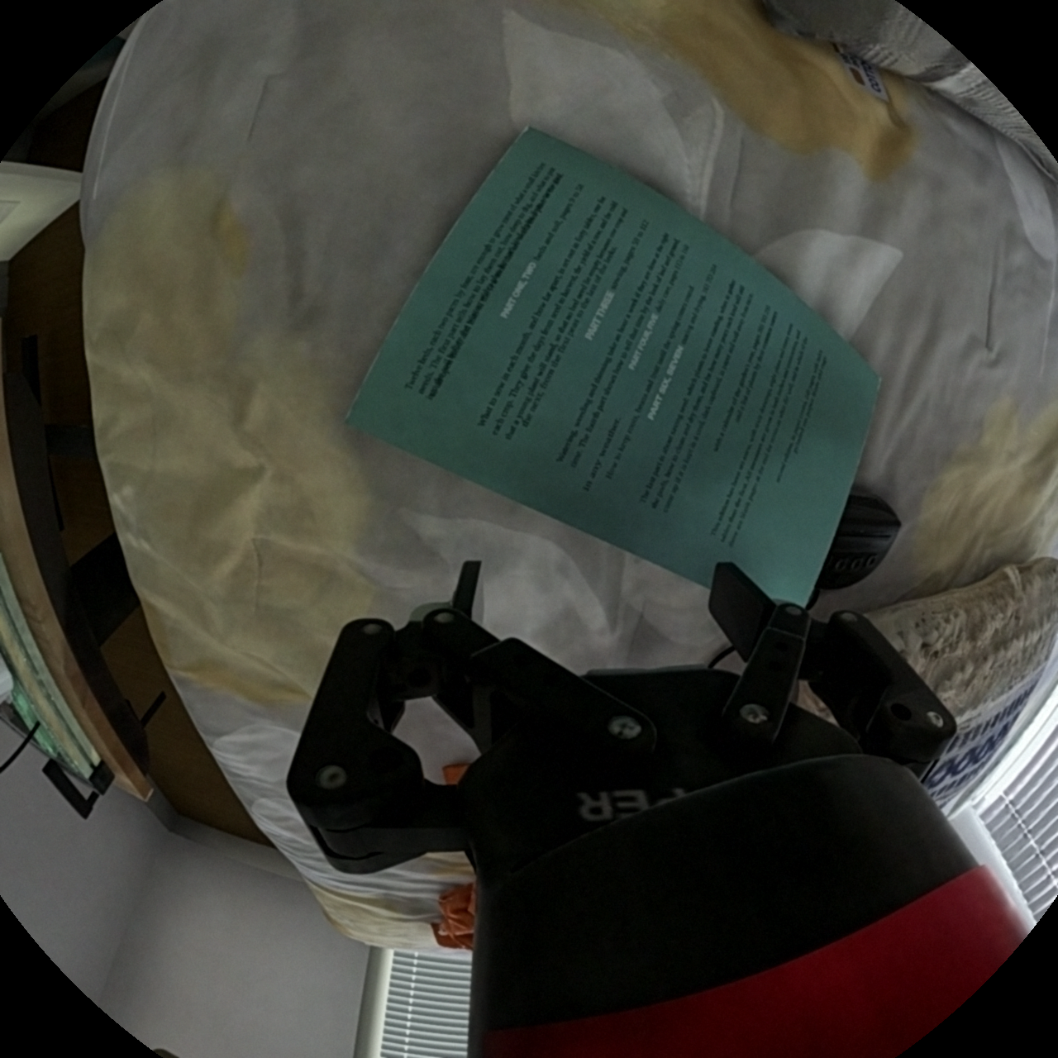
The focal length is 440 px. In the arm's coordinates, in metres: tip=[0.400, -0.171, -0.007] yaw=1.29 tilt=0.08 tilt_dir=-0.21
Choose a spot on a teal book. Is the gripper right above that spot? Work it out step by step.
Teal book: at (569, 329)
Where the gripper would land: (574, 500)
Error right in the image ≈ -0.012 m
Error up in the image ≈ 0.090 m
Image right, in the arm's axes = (cos(yaw), sin(yaw)) = (cos(1.29), sin(1.29)) = (0.277, 0.961)
Image up, in the arm's axes = (-sin(yaw), cos(yaw)) = (-0.961, 0.277)
Move = error right · image right + error up · image up = -0.012 · (0.277, 0.961) + 0.090 · (-0.961, 0.277) = (-0.090, 0.013) m
New position = tip + move = (0.400, -0.171) + (-0.090, 0.013) = (0.310, -0.158) m
Distance to move = √((-0.090)² + 0.013²) = 0.091 m
Lined up (within 0.02 m)? 0.091 ≥ 0.02, so no
